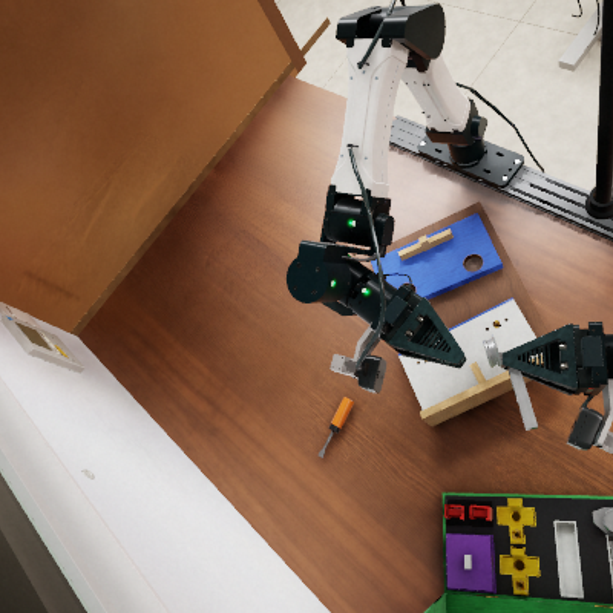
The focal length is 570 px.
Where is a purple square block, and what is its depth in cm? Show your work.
Pixel: (460, 553)
Edges: (445, 562), (493, 562)
Size in pixels = 493 - 445 = 48 px
True size: about 6.5 cm
Distance = focal length * true size / size in pixels = 570 * 6.5 / 48 = 77.2 cm
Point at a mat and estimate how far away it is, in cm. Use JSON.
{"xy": [500, 291], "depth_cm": 95.6}
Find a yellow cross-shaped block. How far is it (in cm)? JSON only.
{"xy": [503, 518], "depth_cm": 81.0}
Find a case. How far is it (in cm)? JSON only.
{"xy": [564, 541], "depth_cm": 78.2}
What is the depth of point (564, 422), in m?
0.844
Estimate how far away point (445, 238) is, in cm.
100.3
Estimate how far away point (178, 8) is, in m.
1.086
